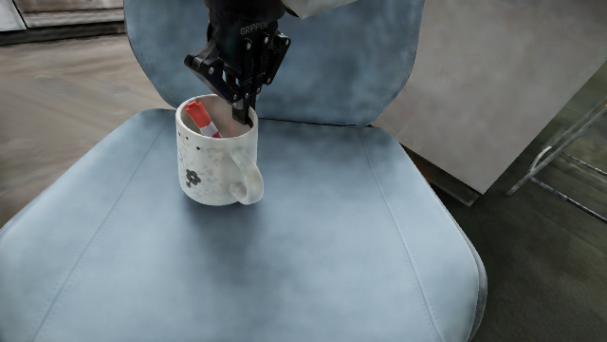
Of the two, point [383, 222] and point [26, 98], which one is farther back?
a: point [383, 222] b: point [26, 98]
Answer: b: point [26, 98]
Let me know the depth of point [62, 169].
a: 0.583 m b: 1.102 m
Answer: b: 1.102 m
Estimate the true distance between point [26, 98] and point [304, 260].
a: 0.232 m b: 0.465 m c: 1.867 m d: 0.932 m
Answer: c: 1.867 m
